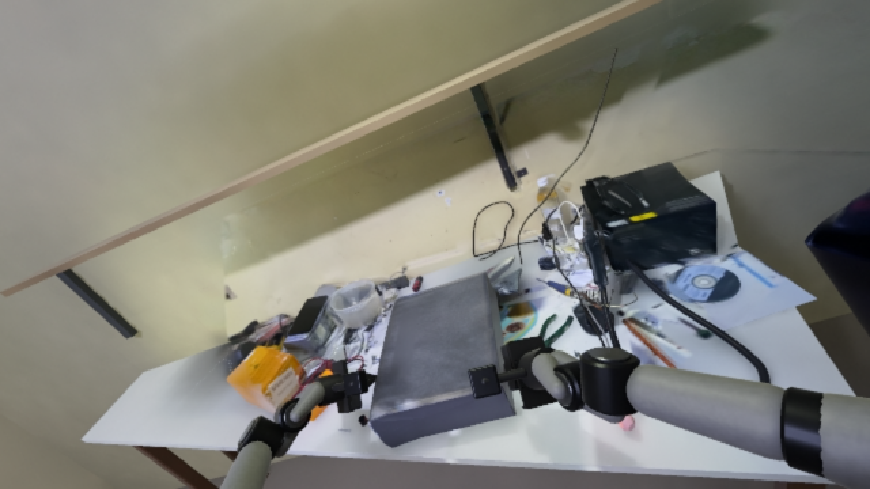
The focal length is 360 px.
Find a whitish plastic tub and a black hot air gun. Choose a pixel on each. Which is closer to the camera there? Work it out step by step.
Whitish plastic tub: at (358, 311), depth ≈ 107.3 cm
Black hot air gun: at (600, 272), depth ≈ 77.0 cm
Compare the depths: 77.0 < 107.3
Closer to the camera: black hot air gun
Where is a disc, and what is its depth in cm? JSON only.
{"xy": [715, 283], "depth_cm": 72.7}
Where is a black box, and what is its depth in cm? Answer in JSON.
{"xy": [665, 242], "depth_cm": 79.2}
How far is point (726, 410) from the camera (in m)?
0.317
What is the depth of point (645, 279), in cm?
77.0
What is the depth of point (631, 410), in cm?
39.3
